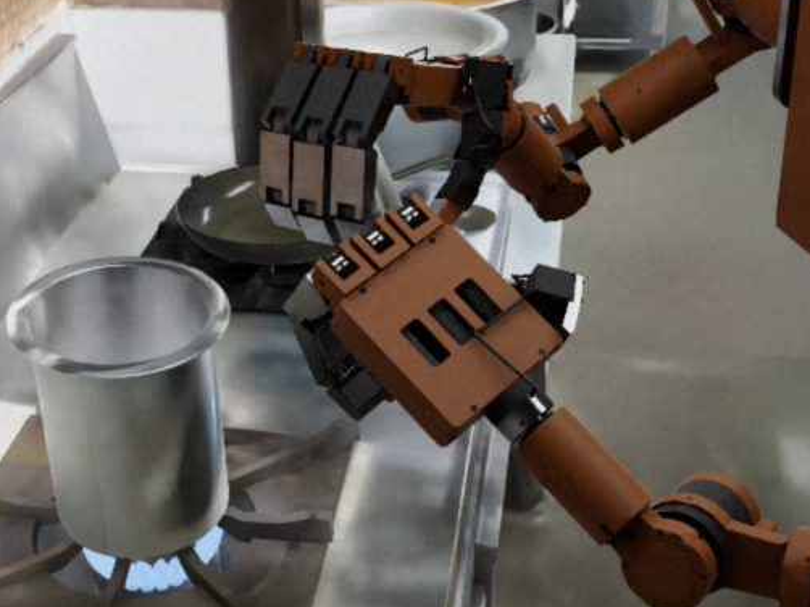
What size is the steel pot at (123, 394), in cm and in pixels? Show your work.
Actual size ≈ 29.1 cm
Edge pixels: (118, 256), (118, 558)
Apparent size = 558 - 256 = 302 px
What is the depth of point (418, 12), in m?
2.989
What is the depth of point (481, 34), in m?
2.854
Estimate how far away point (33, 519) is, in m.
1.408
